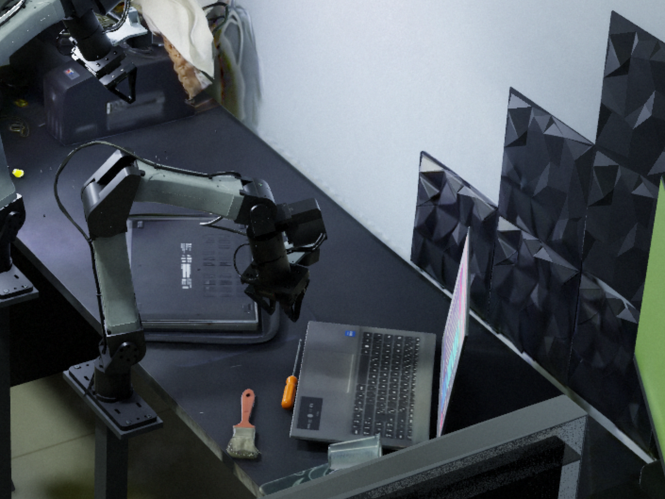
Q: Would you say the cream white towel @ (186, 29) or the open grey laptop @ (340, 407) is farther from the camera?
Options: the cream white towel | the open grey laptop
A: the cream white towel
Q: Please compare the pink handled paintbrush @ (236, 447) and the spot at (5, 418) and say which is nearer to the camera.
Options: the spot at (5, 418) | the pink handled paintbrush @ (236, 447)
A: the pink handled paintbrush @ (236, 447)
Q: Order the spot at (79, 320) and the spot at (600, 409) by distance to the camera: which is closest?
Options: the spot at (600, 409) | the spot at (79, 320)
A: the spot at (600, 409)
